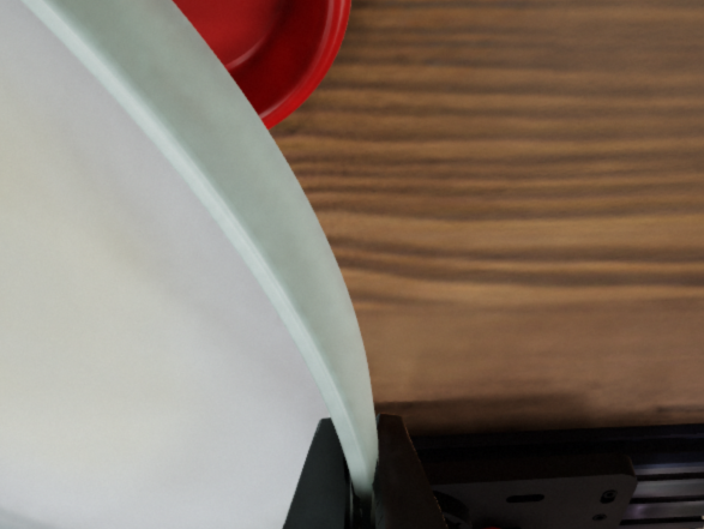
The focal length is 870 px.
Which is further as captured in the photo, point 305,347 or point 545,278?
point 545,278

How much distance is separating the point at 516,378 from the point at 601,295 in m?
0.05

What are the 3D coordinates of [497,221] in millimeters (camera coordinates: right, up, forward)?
(47, 14, 284)

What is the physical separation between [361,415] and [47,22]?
1.87 inches

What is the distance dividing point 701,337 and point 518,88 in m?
0.15

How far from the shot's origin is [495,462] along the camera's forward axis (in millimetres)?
354

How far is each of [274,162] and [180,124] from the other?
16 millimetres

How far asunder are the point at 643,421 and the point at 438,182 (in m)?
0.17

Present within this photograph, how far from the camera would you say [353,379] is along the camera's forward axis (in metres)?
0.09

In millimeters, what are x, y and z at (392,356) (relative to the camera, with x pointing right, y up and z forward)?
(16, -35, 335)

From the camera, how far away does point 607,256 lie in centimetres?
29.9

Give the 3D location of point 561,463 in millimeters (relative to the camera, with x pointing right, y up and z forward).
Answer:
(85, -80, 352)

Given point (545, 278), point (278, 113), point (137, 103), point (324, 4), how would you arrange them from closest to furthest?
point (137, 103)
point (324, 4)
point (278, 113)
point (545, 278)

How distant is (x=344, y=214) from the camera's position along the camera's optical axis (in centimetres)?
27.9

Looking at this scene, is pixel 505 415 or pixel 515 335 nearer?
pixel 515 335

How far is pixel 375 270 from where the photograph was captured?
11.76 inches

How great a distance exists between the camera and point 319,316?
0.263 feet

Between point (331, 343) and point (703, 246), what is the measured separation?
24.8 cm

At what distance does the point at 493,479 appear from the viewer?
1.143 feet

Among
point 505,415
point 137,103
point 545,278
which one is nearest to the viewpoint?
point 137,103

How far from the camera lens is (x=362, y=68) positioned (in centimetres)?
23.9

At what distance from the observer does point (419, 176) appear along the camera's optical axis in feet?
0.88

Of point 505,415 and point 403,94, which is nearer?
point 403,94
